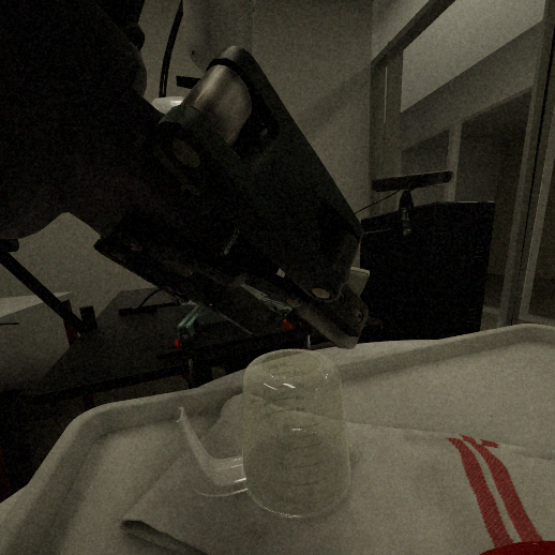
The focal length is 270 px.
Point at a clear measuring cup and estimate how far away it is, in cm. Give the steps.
Location: (300, 468)
Edge pixels: (248, 365), (287, 517)
Span in pixels = √((287 − 248)² + (517 − 365)²) = 157 px
Actual span ≈ 9.5 cm
Depth = focal length × actual span ÷ span in pixels = 270 × 9.5 ÷ 157 = 16.3 cm
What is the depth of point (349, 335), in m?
0.119
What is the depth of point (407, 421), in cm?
26.5
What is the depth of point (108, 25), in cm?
7.1
